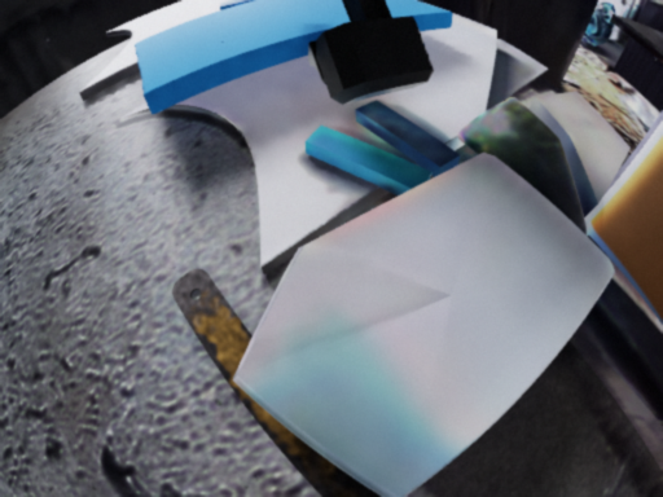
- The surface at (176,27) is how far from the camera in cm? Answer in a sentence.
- The camera is separated from the surface at (176,27) by 26.8 centimeters.
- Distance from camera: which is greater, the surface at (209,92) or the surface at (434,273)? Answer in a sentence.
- Of the surface at (209,92) and the surface at (434,273), the one farther from the camera is the surface at (209,92).
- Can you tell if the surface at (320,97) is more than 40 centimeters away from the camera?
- No
